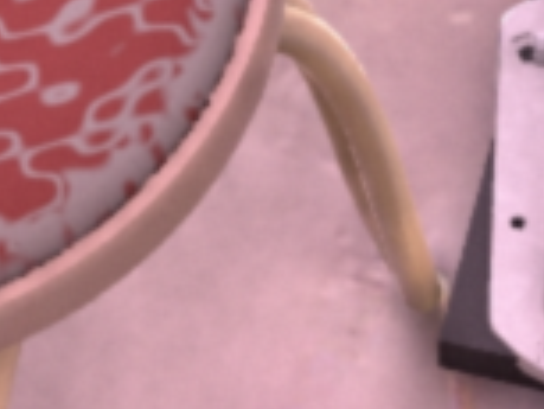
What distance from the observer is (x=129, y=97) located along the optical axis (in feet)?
2.722

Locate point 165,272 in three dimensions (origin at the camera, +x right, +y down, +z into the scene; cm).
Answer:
(-4.3, 2.7, 111.0)

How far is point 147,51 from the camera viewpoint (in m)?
0.835

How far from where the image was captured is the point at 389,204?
1010 millimetres

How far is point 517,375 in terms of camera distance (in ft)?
3.511

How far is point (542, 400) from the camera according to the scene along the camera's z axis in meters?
1.077

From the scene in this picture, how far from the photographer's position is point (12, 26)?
83.8cm

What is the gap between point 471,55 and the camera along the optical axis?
115.2cm

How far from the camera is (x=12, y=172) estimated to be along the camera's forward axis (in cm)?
81.8

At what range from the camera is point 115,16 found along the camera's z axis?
84.0 centimetres
